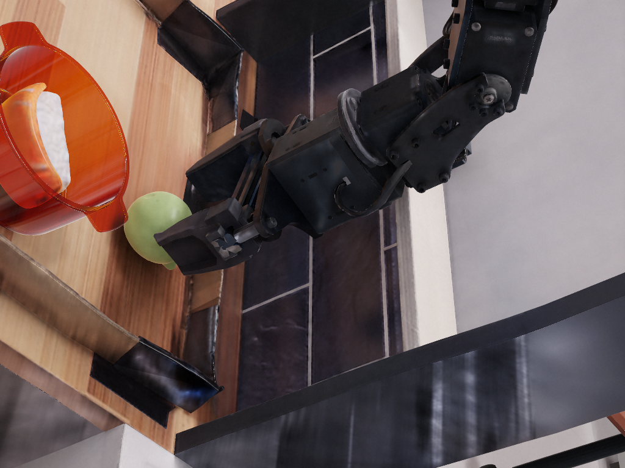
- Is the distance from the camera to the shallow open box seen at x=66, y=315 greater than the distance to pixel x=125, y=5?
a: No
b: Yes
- a
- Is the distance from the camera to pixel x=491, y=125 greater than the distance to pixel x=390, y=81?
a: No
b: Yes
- b
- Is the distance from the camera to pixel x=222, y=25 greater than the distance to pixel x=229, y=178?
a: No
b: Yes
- b
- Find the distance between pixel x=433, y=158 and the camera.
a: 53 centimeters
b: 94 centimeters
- a
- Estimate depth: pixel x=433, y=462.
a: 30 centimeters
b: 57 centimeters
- b
